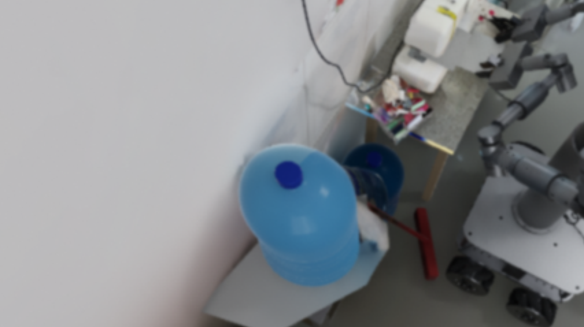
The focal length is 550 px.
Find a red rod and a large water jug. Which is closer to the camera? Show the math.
Red rod: at (425, 234), depth ≈ 226.4 cm
Large water jug: at (300, 238), depth ≈ 112.8 cm
Compare the depths: 112.8 < 226.4
Answer: large water jug
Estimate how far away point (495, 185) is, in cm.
215.3
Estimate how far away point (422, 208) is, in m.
2.315
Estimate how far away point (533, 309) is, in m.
2.101
